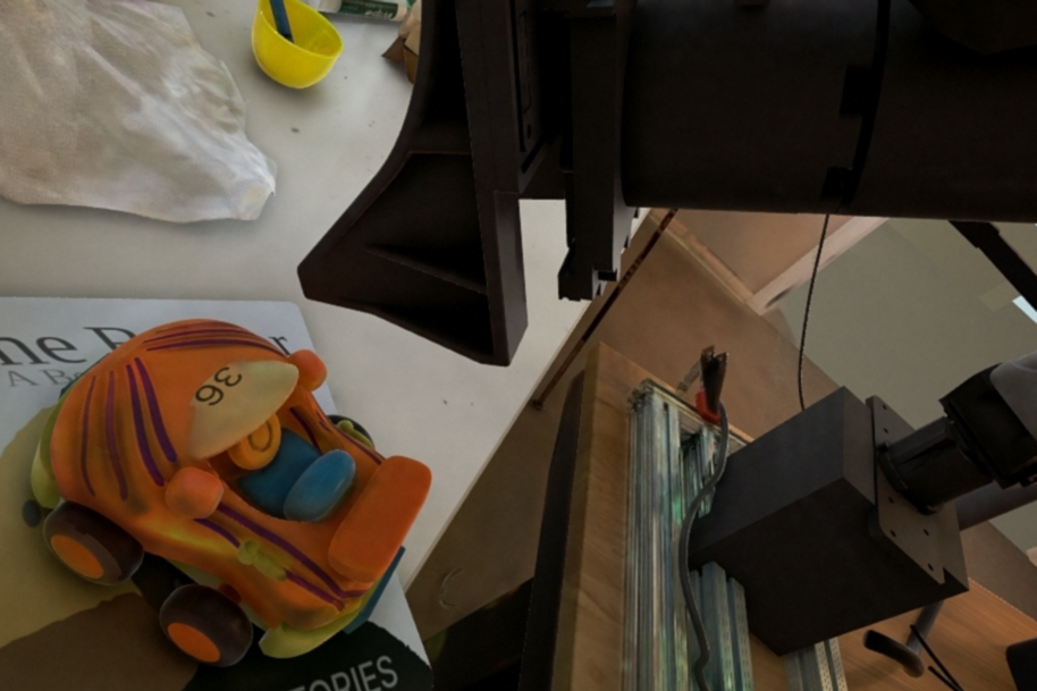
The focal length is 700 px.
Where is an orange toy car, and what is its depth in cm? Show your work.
Position in the image: (295, 517)
Edges: (77, 377), (379, 597)
Span in the image = sqrt((379 - 77)**2 + (597 - 377)**2) = 374 px
Actual span ~ 11.9 cm
Distance = focal length * actual span / span in the image = 700 * 11.9 / 374 = 22.3 cm
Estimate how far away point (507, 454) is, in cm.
193.9
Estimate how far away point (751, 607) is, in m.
0.678
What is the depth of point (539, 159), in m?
0.173
